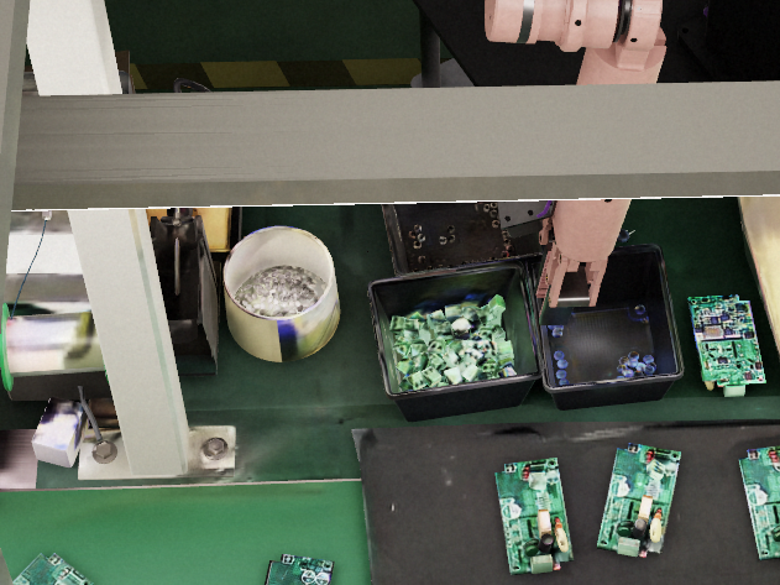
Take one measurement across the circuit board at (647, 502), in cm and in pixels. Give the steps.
Actual span ≈ 4.5 cm
Edge pixels: (608, 494), (670, 507)
Span in the image = √((670 - 608)² + (507 - 494)²) = 63 px
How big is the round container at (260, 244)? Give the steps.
Actual span ≈ 10.0 cm
Edge pixels: (274, 226), (288, 360)
Span in the image = √((288 - 274)² + (360 - 226)²) = 135 px
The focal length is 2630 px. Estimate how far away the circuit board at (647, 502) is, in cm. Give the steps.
Depth = focal length × actual span / span in the image = 2630 × 4.5 / 63 = 187.9 cm
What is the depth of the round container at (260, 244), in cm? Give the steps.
Depth = focal length × actual span / span in the image = 2630 × 10.0 / 135 = 194.8 cm
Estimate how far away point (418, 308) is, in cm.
195.4
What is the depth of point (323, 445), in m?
1.912
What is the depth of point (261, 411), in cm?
192.8
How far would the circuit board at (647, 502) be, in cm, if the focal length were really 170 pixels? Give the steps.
Depth = focal length × actual span / span in the image = 170 × 4.5 / 63 = 12.1 cm
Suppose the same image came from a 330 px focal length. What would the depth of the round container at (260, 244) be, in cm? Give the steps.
Depth = focal length × actual span / span in the image = 330 × 10.0 / 135 = 24.4 cm
